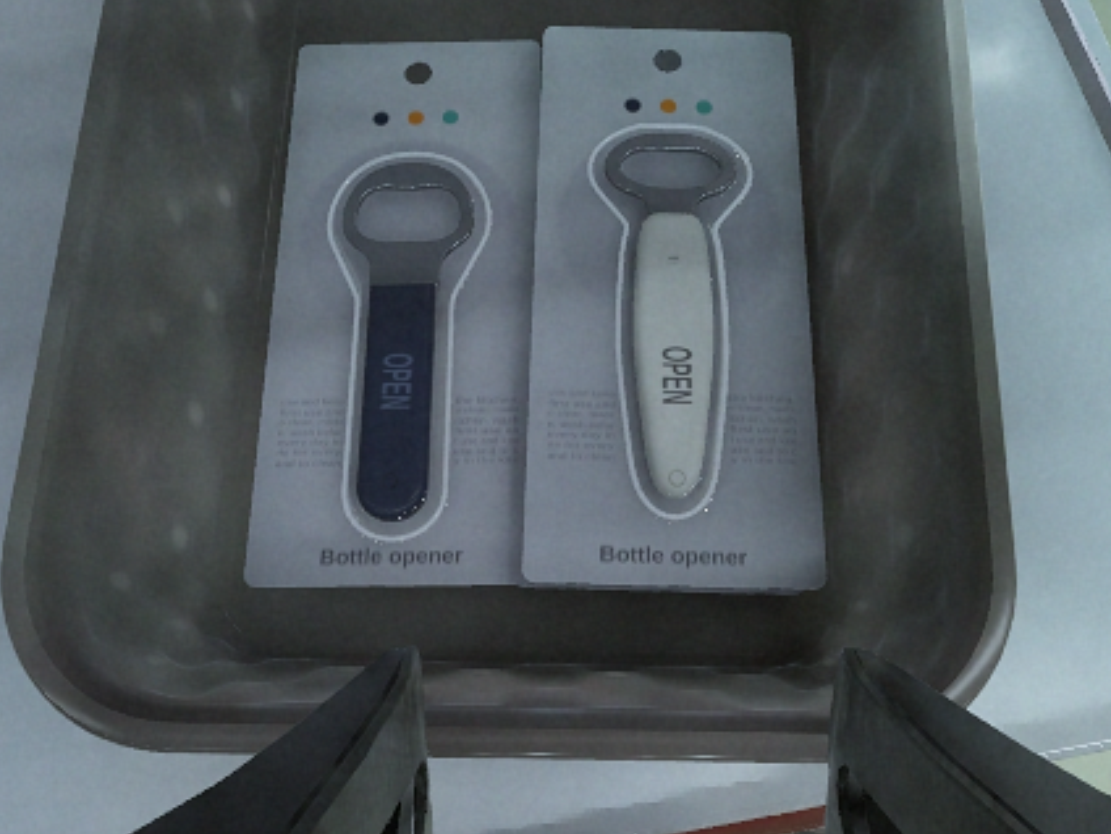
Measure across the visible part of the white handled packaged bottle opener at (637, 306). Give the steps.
True span ≈ 7.2 cm
Opposite edges: (531, 304), (809, 311)
Span in the image = √((809 - 531)² + (311 - 304)²) = 278 px
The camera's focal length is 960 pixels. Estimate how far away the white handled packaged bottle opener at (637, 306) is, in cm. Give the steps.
Depth = focal length × true span / span in the image = 960 × 7.2 / 278 = 24.9 cm
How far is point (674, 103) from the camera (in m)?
0.272
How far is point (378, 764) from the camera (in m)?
0.078
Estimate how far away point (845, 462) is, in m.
0.233
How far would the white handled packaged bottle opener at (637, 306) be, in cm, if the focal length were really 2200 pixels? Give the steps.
Depth = focal length × true span / span in the image = 2200 × 7.2 / 278 = 57.0 cm
